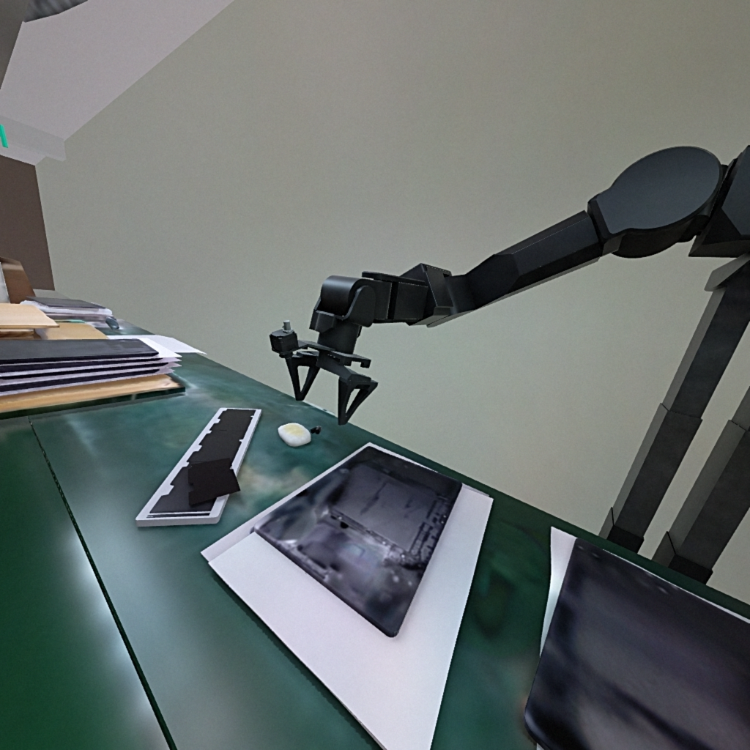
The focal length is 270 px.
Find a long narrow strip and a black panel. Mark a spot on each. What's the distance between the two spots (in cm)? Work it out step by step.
Long narrow strip: at (173, 502), depth ~ 29.6 cm
Black panel: at (330, 536), depth ~ 27.5 cm
Gap in the image plane ~ 17.6 cm
Depth gap = 29.6 - 27.5 = 2.1 cm
Straight-line distance = sqrt(gap in the image plane**2 + depth gap**2) = sqrt(17.6**2 + 2.1**2) = 17.7 cm
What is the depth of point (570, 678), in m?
0.196
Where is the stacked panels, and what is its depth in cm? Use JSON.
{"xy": [9, 381], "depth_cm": 44.6}
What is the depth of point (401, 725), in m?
0.162
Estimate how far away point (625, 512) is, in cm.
56.6
